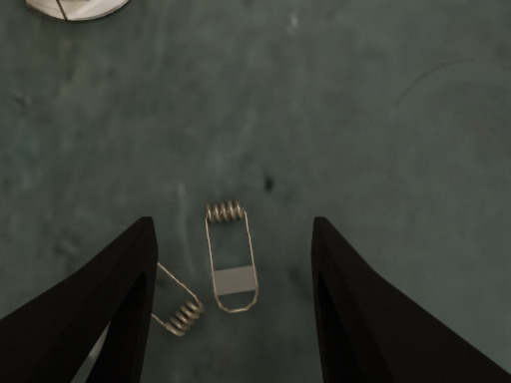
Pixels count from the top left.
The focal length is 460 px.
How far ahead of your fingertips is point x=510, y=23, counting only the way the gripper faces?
Approx. 8.9 cm
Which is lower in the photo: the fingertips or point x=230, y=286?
Point x=230, y=286
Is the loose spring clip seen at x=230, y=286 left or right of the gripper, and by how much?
Left 0.3 cm
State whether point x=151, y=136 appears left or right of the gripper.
Left
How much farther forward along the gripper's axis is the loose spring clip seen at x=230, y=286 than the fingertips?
Approx. 1.7 cm
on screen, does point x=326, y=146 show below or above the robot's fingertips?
Above
